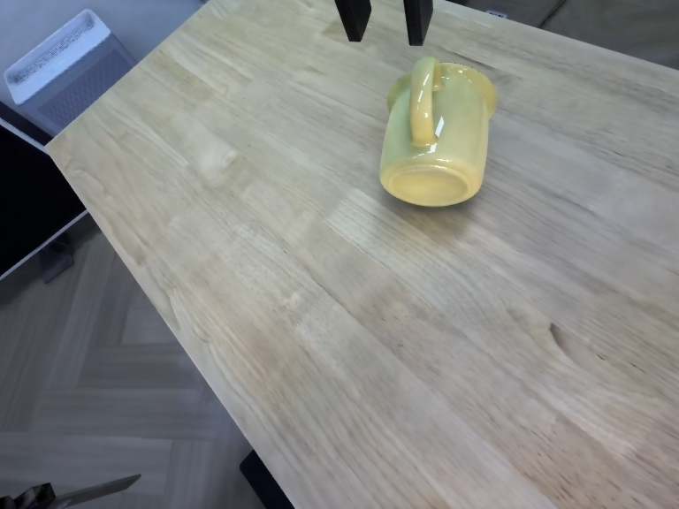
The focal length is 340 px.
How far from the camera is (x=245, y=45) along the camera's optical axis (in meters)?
0.51

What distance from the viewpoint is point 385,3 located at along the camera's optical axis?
467 millimetres

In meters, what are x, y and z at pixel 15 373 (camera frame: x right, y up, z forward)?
(-1.205, -0.442, 1.282)

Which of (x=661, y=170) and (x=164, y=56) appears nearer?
(x=661, y=170)

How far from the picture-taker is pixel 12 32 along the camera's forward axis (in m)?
1.12

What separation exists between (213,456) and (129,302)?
2.108 feet

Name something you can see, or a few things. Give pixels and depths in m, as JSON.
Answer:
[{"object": "yellow cup", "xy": [449, 100], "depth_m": 0.267}]

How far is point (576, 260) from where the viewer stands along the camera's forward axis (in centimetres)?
28.2

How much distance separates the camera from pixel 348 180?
1.215 ft

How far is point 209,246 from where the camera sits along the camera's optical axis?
38.5 centimetres

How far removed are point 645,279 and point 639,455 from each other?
124 mm

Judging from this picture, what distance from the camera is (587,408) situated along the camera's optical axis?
243 millimetres

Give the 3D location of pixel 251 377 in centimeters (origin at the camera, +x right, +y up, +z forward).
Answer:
(-8.0, -11.3, 31.5)

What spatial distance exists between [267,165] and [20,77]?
1.26 meters

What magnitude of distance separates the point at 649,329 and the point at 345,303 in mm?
231

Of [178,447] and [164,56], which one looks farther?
[178,447]

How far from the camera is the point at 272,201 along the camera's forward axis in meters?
0.39
